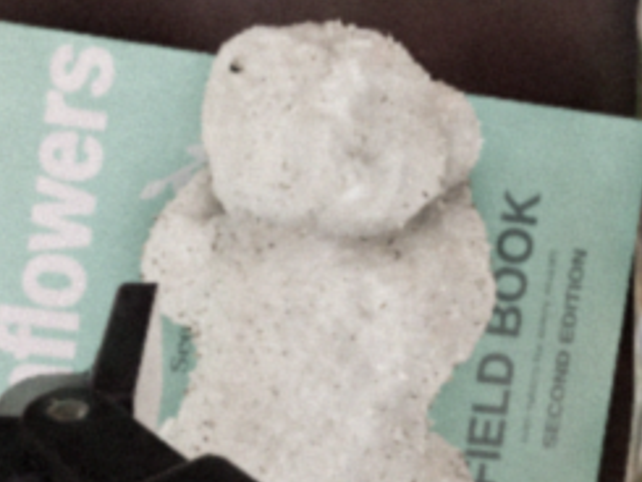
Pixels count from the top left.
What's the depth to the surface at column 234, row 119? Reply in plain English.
Somewhere near 25.1 cm.
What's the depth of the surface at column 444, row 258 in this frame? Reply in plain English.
Close to 26.0 cm.
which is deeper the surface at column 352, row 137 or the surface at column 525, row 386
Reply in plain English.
I think the surface at column 525, row 386.
